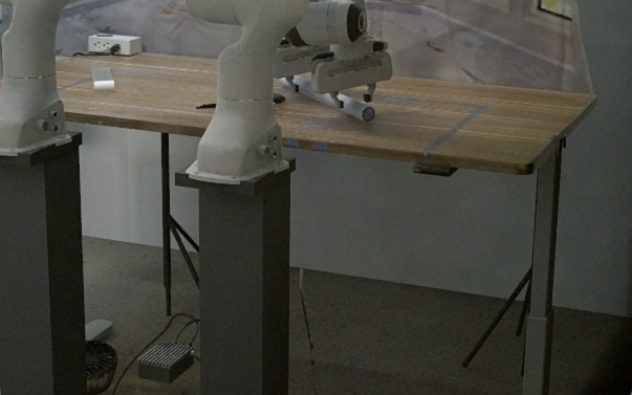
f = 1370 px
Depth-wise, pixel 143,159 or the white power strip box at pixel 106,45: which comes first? The white power strip box at pixel 106,45.
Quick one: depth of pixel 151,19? 3.93 metres.
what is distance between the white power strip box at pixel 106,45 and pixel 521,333 1.54 metres.
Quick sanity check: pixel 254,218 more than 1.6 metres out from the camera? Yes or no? Yes.
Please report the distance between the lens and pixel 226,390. 2.82 metres.
